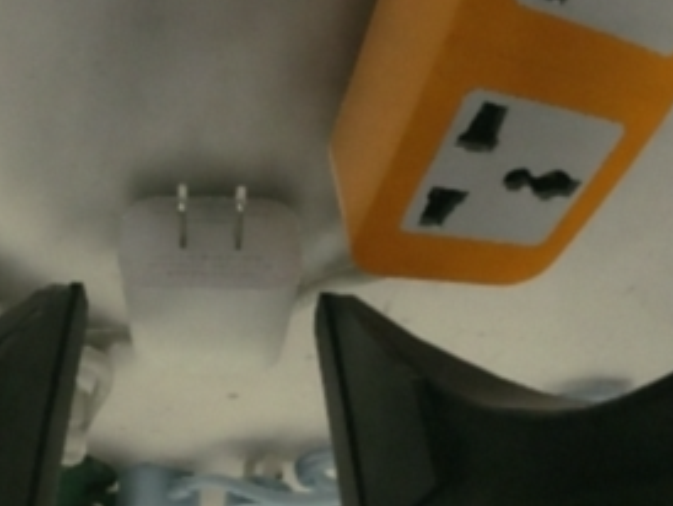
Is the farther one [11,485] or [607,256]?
[607,256]

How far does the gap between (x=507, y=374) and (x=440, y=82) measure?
0.632ft

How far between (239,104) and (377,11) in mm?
36

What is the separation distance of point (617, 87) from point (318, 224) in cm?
8.8

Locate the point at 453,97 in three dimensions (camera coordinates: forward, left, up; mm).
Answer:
(90, -19, 24)

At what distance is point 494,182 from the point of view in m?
0.107

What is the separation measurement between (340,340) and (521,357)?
13.1 centimetres

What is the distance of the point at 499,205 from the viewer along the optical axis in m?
0.112

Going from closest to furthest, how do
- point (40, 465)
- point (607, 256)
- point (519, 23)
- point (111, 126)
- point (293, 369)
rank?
point (519, 23) < point (40, 465) < point (111, 126) < point (607, 256) < point (293, 369)

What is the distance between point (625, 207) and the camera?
6.67 inches

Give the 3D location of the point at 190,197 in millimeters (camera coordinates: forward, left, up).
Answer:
(143, 36, 14)

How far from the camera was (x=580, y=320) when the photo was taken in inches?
8.76

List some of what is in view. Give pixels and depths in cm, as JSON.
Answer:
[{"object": "light blue power strip", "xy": [158, 487], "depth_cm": 29.1}, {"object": "white plug charger", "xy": [212, 313], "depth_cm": 13.6}]

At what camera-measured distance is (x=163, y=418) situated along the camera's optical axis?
253mm

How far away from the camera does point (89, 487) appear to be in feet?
0.882

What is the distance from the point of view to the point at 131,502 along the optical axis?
0.283 meters

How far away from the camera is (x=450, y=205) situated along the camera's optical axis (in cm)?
11.2

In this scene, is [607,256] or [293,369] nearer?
[607,256]
